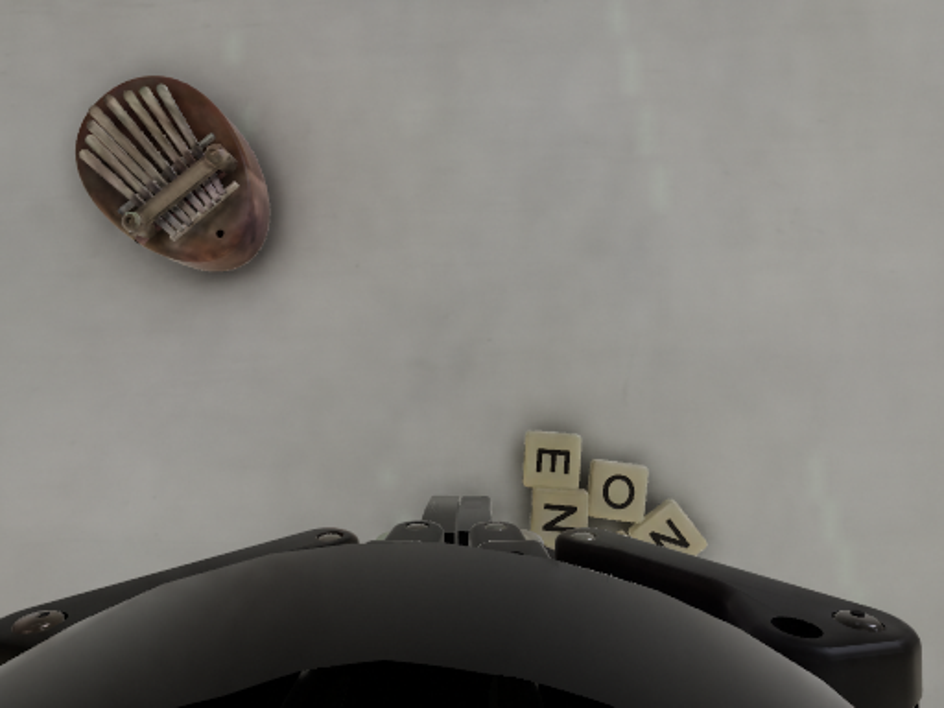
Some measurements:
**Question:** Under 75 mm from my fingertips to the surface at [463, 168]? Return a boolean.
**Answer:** False

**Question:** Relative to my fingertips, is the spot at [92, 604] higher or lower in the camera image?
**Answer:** Lower

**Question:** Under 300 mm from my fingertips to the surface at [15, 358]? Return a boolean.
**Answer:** True

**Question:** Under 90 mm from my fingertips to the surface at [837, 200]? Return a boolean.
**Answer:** False

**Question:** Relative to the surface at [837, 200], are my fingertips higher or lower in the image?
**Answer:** Lower

